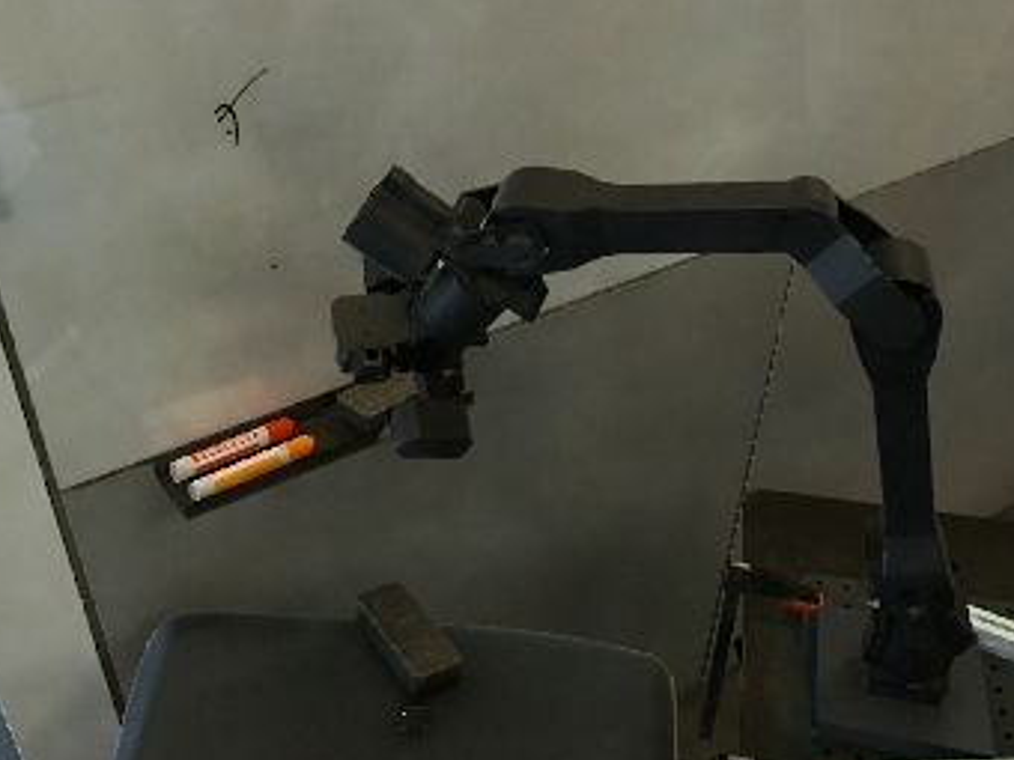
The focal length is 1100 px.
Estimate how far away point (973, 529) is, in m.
1.167
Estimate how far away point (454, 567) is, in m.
1.361
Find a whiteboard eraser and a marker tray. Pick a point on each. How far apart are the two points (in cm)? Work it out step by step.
Whiteboard eraser: pixel (404, 630), depth ~ 102.5 cm
Marker tray: pixel (326, 442), depth ~ 105.6 cm
Difference in the image plane ~ 19.1 cm
Depth difference = 105.6 - 102.5 = 3.1 cm
Straight-line distance = sqrt(difference in the image plane**2 + depth difference**2) = sqrt(19.1**2 + 3.1**2) = 19.3 cm
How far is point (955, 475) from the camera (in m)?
2.060
